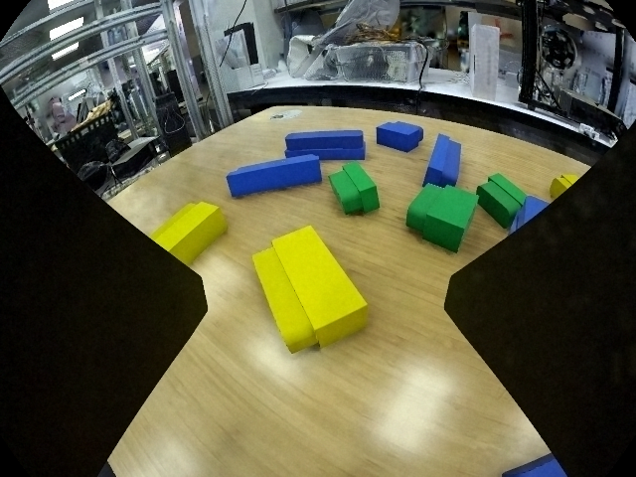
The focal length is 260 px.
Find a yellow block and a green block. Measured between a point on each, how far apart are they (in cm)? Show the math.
Yellow block: at (294, 263), depth ≈ 19.6 cm
Green block: at (356, 188), depth ≈ 26.7 cm
Gap in the image plane ≈ 9.3 cm
Depth gap = 26.7 − 19.6 = 7.1 cm
Distance = √(gap in the image plane² + depth gap²) = √(9.3² + 7.1²) = 11.7 cm
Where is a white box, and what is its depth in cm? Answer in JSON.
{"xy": [489, 35], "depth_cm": 39.4}
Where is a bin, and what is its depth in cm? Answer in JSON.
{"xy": [392, 60], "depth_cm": 62.7}
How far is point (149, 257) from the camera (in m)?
0.044
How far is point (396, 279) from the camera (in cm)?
21.0
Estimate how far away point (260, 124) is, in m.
0.612
